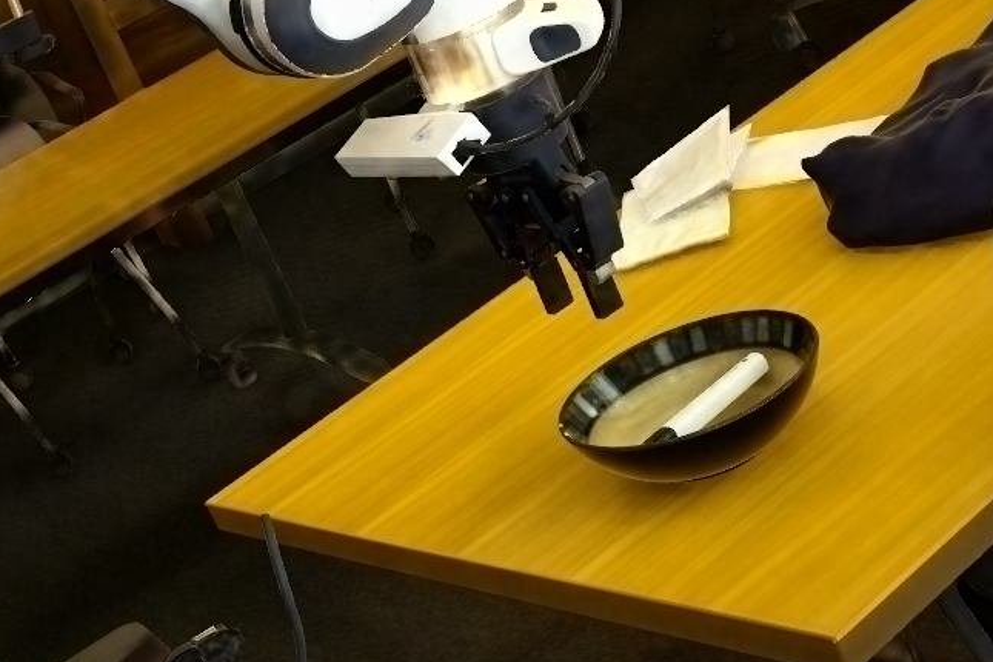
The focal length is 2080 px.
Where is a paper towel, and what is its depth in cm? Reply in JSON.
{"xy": [704, 165], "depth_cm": 204.4}
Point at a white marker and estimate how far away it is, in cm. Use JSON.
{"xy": [719, 394], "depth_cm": 153.8}
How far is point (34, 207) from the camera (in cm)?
334.3
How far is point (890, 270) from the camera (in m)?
1.714
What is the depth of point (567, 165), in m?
1.399
